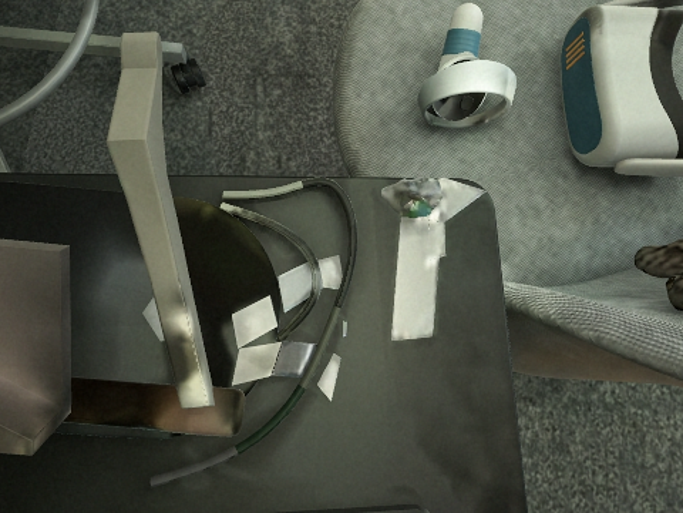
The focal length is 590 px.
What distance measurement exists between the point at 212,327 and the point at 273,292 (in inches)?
1.27

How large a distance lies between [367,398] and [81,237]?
0.511ft

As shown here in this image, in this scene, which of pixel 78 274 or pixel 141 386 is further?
pixel 78 274

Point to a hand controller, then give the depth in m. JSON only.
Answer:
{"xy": [457, 101], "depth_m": 0.621}

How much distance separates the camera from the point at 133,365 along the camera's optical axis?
26.9 cm

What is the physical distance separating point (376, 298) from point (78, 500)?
161mm

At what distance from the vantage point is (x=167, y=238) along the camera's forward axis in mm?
162

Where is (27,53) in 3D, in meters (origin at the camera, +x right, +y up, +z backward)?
(-0.624, 0.403, -1.176)

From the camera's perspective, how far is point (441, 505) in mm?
268

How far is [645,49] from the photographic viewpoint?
1.898ft

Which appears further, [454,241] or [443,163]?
[443,163]

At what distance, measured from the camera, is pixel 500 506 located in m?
0.269

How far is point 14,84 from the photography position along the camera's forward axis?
3.801ft

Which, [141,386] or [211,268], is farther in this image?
[211,268]

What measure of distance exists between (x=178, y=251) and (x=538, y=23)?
631 millimetres

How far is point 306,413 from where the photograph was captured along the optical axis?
0.274 m

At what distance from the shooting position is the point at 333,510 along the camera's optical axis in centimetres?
26.1

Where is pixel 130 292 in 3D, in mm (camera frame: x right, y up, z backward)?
(-99, -17, -276)

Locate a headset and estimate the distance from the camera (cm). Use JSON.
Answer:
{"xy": [602, 54], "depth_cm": 57.4}
